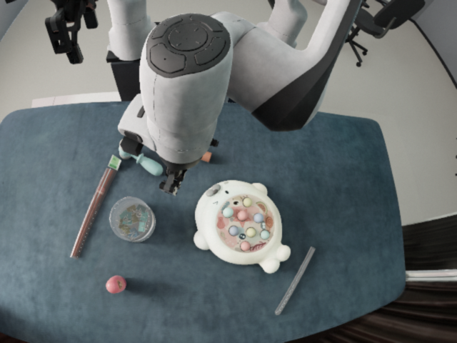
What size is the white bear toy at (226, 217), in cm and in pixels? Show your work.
Actual size ≈ 21.5 cm
Opposite edges: (195, 209), (281, 233)
Size in the image = √((281 − 195)² + (233 − 209)²) = 89 px
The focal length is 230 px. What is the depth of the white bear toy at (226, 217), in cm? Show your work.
Distance = focal length × actual size ÷ size in the image = 230 × 21.5 ÷ 89 = 55.6 cm
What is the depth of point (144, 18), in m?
0.559
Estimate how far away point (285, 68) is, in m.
0.216
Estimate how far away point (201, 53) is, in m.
0.159
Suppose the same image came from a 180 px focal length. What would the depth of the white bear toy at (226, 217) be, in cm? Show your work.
Distance = focal length × actual size ÷ size in the image = 180 × 21.5 ÷ 89 = 43.5 cm
